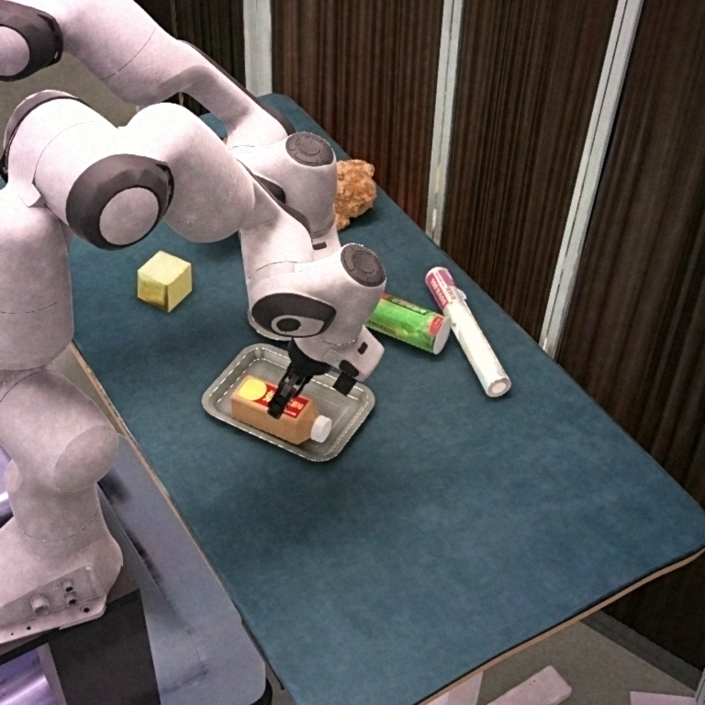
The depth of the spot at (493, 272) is 2.2 m.
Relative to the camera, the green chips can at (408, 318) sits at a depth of 2.0 m.
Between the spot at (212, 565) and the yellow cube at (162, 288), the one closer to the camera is the spot at (212, 565).
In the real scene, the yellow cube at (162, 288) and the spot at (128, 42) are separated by 0.6 m, point to point.
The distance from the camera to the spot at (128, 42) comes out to 1.5 m.
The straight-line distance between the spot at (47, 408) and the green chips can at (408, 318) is 0.8 m.
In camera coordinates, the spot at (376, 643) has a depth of 1.6 m.
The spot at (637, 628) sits 2.3 m from the camera.
